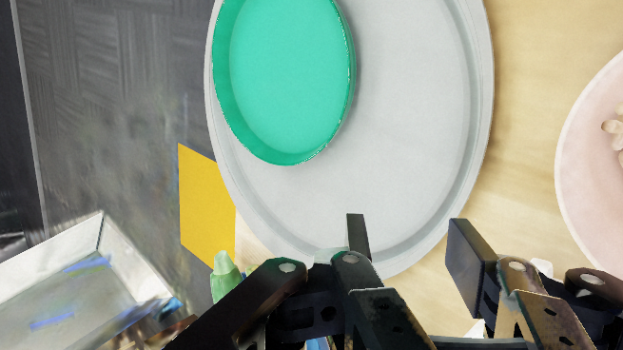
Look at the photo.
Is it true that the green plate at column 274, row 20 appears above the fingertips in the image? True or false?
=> true
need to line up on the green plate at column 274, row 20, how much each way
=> 8.6 centimeters to the left, then 10.9 centimeters up
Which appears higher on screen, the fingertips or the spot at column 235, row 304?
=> the fingertips
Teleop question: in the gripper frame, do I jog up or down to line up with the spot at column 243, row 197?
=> down
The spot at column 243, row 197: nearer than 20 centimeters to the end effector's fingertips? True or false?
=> false
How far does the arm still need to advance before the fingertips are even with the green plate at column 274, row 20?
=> 24.5 centimeters
